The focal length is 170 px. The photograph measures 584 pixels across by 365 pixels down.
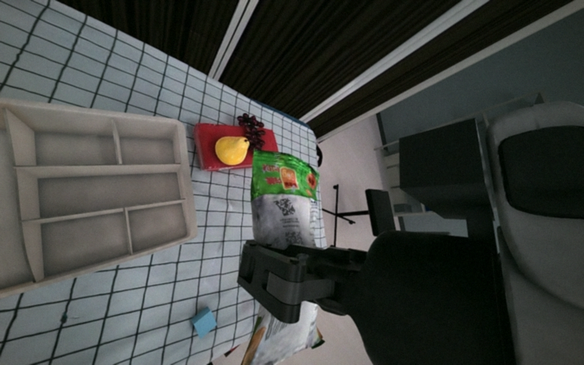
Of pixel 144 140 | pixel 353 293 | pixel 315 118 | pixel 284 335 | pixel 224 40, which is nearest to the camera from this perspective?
pixel 353 293

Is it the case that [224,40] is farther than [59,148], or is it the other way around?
[224,40]

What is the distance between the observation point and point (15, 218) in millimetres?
156

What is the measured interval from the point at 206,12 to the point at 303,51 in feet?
1.138

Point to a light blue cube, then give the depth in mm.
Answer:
[202,322], 352 mm

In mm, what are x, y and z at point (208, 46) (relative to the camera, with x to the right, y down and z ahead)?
(-329, -535, 664)

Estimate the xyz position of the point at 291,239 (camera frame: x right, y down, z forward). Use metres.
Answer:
(-0.001, 0.056, 0.164)

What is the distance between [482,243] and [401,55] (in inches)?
33.61

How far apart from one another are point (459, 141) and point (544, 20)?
4.183 ft

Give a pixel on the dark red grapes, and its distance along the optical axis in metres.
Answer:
(252, 138), 0.476 metres

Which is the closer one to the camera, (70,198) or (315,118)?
(70,198)

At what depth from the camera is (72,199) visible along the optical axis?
0.589ft

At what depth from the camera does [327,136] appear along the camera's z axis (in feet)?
4.820

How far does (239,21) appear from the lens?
581mm

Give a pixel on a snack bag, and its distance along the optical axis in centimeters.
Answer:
(279, 177), 19.4 centimeters

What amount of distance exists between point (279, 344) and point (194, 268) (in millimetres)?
339

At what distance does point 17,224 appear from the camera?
156 millimetres

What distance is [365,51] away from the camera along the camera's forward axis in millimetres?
651

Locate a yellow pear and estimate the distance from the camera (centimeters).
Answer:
(231, 153), 39.0 centimeters

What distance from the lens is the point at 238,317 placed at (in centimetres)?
42.2

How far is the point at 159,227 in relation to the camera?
0.220 metres
